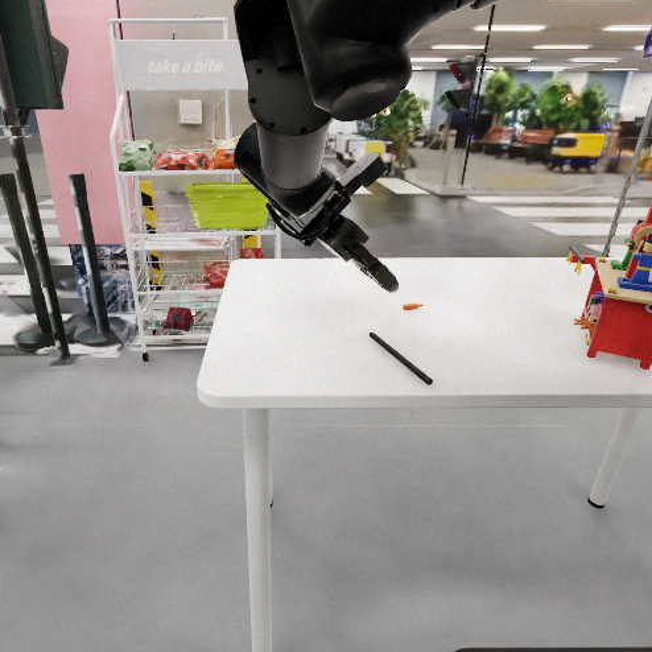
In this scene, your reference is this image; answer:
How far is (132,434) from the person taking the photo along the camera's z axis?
5.317 ft

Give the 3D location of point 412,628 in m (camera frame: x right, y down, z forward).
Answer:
(0.193, 0.711, 1.110)

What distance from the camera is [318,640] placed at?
1.059 m

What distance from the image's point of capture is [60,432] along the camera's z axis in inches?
62.96

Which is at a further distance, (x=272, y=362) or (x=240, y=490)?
(x=240, y=490)

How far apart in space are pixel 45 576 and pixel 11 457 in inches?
21.95

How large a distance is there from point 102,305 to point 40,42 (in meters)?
1.206

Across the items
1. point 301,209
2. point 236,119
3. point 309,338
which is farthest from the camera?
point 236,119

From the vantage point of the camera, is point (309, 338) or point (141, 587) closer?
point (309, 338)

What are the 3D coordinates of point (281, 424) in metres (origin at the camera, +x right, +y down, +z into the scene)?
(-0.189, 0.382, 1.748)

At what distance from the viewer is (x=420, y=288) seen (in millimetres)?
953

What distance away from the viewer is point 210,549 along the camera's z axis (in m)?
1.232

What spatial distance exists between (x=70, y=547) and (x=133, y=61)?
189.0cm

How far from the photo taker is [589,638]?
1.143 m

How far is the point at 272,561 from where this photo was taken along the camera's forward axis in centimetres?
122.2

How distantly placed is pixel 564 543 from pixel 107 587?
1.264m

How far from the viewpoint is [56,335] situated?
1.940 m
